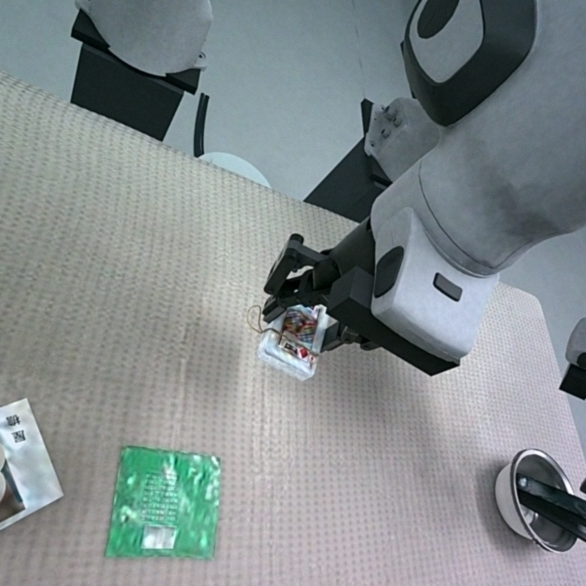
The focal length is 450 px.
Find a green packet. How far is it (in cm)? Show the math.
Pixel: (185, 519)
Edges: (114, 500), (217, 511)
Span in the image = √((217 - 114)² + (511 - 500)²) = 104 px
Actual span ≈ 9.7 cm
Depth = focal length × actual span / span in the image = 450 × 9.7 / 104 = 42.0 cm
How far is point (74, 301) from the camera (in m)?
0.45
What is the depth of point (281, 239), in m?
0.64
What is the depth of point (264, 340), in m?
0.42
